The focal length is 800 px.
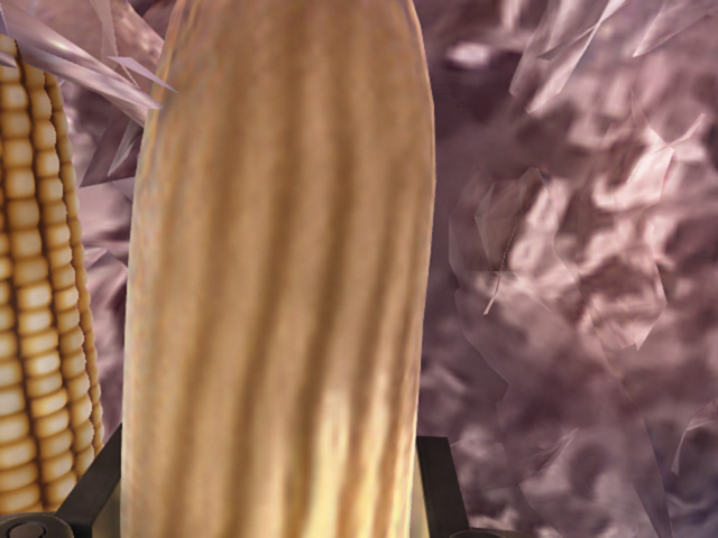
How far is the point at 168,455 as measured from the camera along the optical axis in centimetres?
11.9

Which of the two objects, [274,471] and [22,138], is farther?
[22,138]

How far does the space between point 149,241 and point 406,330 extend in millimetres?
41

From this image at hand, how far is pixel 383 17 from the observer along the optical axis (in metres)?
0.111

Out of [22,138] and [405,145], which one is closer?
[405,145]

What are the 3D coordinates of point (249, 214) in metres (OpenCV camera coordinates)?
(-0.015, -0.007, 0.108)

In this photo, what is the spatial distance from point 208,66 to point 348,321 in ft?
0.132

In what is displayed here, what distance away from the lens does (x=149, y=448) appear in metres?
0.122

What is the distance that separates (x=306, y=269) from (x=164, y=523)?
0.154 ft

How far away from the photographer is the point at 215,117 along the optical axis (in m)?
0.106

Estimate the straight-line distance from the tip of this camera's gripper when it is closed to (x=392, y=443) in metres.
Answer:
0.042

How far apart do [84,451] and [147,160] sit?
73mm

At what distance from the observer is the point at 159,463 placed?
0.121m

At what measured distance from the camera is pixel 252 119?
106mm

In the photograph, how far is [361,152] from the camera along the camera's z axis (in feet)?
0.366

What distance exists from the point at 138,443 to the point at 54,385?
3.5 centimetres

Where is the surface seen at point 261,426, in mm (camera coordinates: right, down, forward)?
(-14, 23, 115)

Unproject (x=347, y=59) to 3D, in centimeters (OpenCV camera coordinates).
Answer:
(-0.2, -2.9, 10.9)

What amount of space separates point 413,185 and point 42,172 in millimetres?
71

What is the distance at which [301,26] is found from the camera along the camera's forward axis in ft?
0.347

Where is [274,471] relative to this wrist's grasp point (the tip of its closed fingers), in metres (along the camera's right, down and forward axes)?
(0.002, -0.010, -0.044)

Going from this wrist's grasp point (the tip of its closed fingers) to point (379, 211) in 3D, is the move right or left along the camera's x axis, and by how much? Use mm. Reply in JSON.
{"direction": "right", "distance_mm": 18}

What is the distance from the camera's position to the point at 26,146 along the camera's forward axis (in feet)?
0.461

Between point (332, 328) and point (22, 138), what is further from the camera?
point (22, 138)
